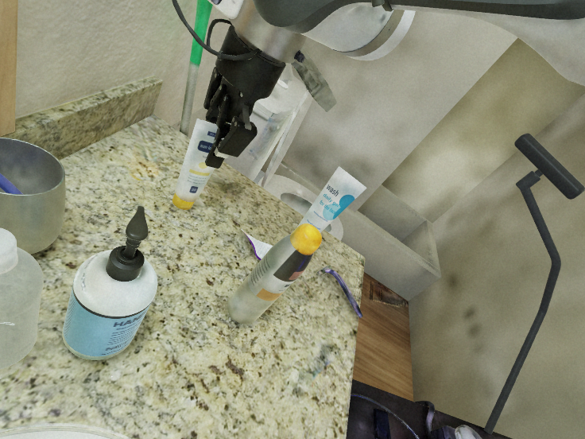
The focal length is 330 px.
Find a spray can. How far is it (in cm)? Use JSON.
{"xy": [271, 286], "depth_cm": 42.3}
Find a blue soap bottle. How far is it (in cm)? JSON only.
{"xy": [108, 313], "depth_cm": 28.7}
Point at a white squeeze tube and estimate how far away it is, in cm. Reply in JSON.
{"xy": [338, 195], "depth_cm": 57.4}
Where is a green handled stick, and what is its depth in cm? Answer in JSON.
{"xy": [191, 87], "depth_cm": 62.8}
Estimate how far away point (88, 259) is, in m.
0.293
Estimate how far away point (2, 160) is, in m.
0.344
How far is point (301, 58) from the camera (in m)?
0.389
